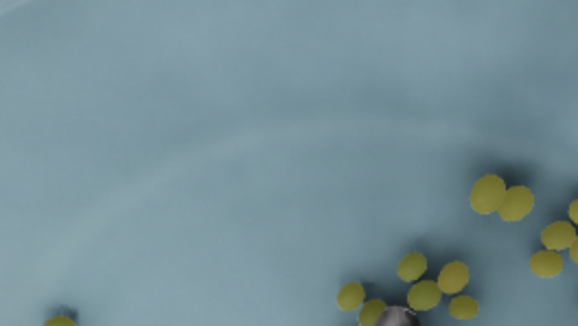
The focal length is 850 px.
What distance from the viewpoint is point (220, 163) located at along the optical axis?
124 millimetres

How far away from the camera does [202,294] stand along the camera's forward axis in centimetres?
13.5

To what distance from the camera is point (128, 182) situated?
126mm

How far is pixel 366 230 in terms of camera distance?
126 mm

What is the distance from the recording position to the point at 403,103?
113 millimetres

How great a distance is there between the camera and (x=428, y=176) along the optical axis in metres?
0.120

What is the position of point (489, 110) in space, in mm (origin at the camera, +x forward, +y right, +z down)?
(111, 26, -7)

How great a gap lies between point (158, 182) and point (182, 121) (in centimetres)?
1.3

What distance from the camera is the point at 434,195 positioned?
121 millimetres

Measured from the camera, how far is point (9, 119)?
0.370 feet

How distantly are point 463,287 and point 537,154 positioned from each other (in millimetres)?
25

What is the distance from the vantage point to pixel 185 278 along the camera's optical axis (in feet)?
0.441

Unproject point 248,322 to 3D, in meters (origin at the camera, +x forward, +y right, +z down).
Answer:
(0.137, -0.006, 0.025)

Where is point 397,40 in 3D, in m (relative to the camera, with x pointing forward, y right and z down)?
(0.103, 0.013, -0.015)
